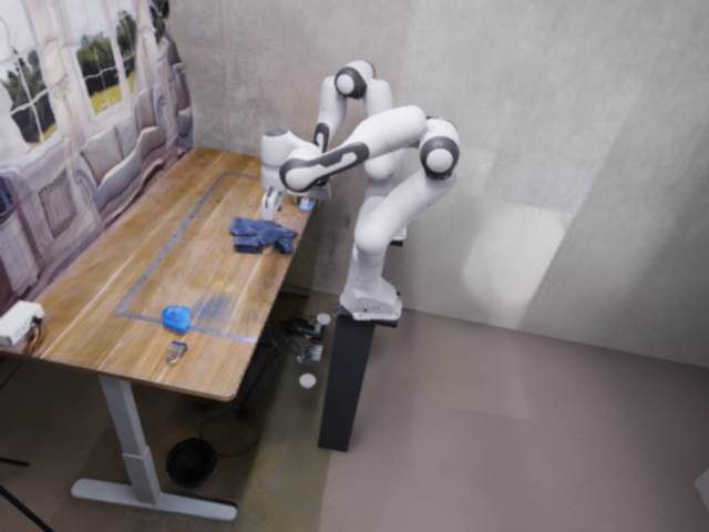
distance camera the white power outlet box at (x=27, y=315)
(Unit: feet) 4.5 ft
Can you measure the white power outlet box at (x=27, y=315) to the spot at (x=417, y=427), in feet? 5.7 ft
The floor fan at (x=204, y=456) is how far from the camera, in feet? 6.5 ft
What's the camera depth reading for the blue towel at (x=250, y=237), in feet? 6.0 ft
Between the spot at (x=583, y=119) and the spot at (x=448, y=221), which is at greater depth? the spot at (x=448, y=221)
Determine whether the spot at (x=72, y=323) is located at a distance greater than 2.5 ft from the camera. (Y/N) Y
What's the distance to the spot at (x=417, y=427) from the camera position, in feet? 7.6 ft
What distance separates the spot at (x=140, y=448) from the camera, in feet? 5.3 ft
